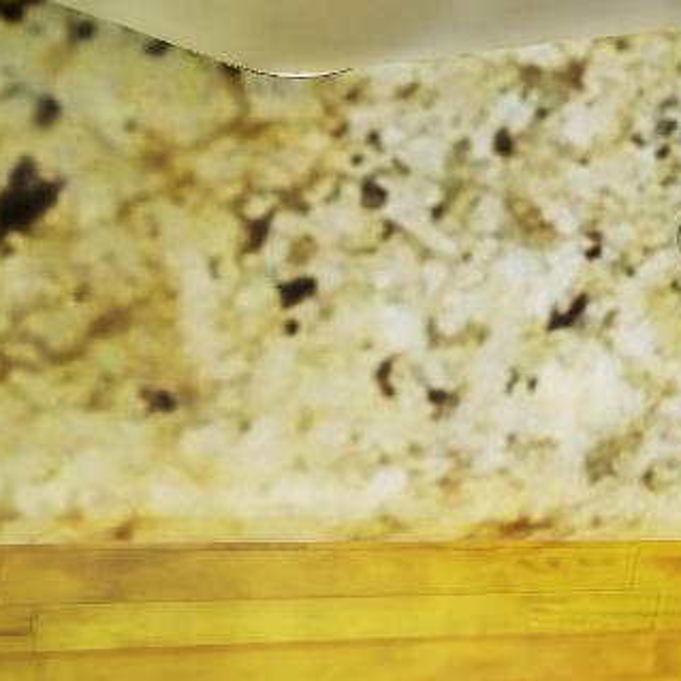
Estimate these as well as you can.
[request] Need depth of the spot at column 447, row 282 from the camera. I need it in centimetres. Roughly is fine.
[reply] 27 centimetres
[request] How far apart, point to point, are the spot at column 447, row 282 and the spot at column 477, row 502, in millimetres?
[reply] 58 millimetres
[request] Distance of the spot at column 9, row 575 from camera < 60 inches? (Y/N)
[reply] Y
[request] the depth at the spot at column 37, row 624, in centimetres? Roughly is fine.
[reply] 118 centimetres
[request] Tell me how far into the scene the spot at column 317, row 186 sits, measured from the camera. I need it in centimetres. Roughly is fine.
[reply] 25 centimetres
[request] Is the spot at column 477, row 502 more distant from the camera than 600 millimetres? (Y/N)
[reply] N
